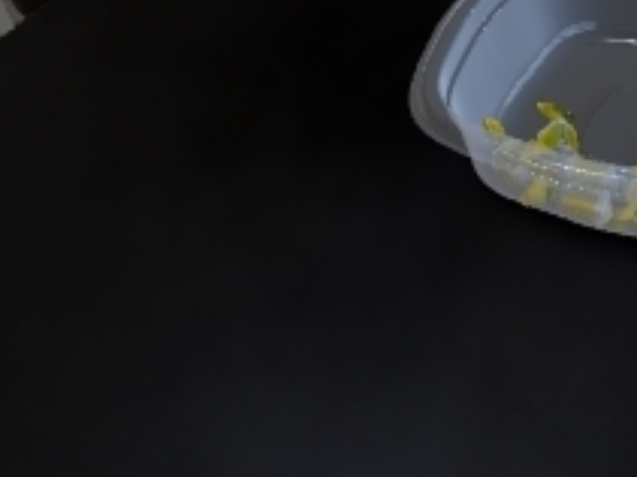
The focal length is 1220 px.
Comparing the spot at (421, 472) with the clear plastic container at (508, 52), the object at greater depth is the clear plastic container at (508, 52).
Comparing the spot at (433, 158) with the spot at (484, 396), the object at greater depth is the spot at (433, 158).
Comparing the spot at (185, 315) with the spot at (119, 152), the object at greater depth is the spot at (119, 152).
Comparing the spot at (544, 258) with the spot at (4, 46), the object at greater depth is the spot at (4, 46).
